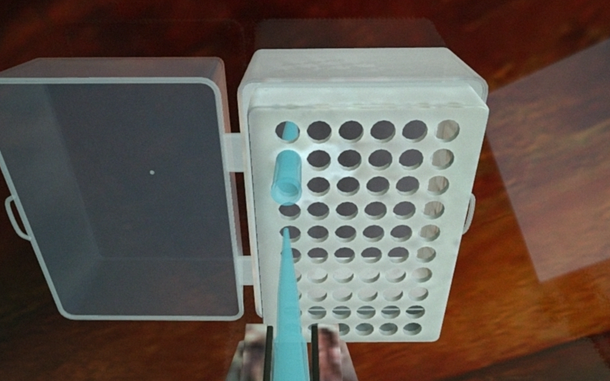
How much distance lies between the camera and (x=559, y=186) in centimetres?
23.9

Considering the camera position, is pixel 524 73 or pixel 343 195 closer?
pixel 343 195

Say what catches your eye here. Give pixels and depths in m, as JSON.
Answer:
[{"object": "white pipette tip holder", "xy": [405, 133], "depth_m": 0.219}]

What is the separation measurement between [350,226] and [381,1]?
110 mm

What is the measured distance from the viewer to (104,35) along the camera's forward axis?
0.643 ft

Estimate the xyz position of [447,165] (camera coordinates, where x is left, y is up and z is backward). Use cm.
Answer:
(-4.9, 0.8, -16.6)

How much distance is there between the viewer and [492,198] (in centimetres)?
24.2

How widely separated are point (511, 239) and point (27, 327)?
28.7 cm

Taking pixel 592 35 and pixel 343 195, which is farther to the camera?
pixel 592 35

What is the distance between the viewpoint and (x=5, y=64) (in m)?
0.202

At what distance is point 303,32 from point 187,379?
241 millimetres

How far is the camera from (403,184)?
23.4 cm

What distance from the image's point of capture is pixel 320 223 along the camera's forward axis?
0.581 ft

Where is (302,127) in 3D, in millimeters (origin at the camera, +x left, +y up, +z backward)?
(1, 21, -156)

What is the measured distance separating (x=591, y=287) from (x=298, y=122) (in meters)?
0.220

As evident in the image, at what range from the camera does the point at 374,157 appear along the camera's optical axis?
8.89 inches

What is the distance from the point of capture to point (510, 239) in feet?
0.843

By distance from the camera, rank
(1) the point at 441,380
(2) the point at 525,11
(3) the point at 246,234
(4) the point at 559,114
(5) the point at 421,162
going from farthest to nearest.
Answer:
(1) the point at 441,380 → (3) the point at 246,234 → (4) the point at 559,114 → (2) the point at 525,11 → (5) the point at 421,162
